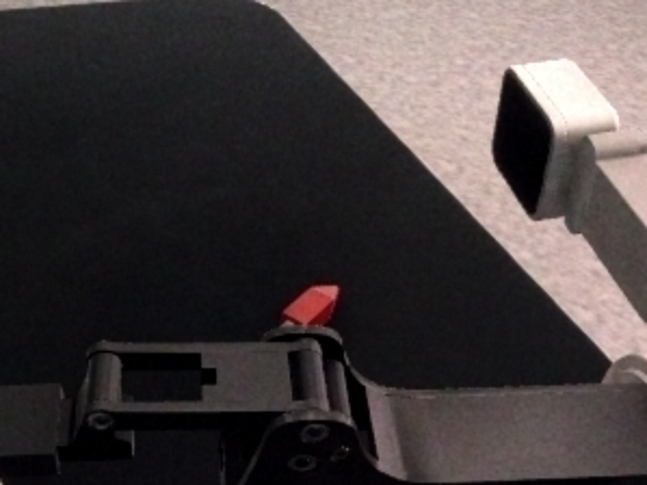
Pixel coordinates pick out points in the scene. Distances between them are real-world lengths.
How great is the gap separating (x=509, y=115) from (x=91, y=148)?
13.39 inches

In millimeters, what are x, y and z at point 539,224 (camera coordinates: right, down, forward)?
(408, -36, 1964)

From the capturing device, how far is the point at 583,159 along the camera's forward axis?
1.073ft

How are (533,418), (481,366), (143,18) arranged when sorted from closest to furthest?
(533,418) → (481,366) → (143,18)

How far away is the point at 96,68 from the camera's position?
0.70m

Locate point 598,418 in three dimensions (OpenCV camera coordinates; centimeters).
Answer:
(6.1, 3.9, 23.5)

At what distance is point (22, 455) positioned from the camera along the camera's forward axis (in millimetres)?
203

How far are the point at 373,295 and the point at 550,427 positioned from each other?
0.32m

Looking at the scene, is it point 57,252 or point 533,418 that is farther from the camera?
point 57,252

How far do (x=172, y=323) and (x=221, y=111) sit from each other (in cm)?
21.4

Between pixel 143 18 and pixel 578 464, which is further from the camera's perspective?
pixel 143 18

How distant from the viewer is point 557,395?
23.9cm

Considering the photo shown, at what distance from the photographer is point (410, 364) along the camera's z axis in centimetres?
51.5

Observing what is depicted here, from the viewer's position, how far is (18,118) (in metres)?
0.64

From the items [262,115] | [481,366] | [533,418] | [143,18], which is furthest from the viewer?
[143,18]

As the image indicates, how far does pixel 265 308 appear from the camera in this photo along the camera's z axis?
531 millimetres

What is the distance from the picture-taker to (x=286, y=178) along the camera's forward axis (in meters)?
0.63

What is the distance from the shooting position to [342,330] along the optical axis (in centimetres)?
52.7

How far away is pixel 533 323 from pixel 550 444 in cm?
33.3

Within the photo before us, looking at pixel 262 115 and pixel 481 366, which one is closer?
pixel 481 366

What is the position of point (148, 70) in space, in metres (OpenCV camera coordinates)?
(-0.124, -0.122, 0.710)

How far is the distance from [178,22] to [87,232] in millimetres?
275

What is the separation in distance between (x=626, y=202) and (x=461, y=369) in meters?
0.23
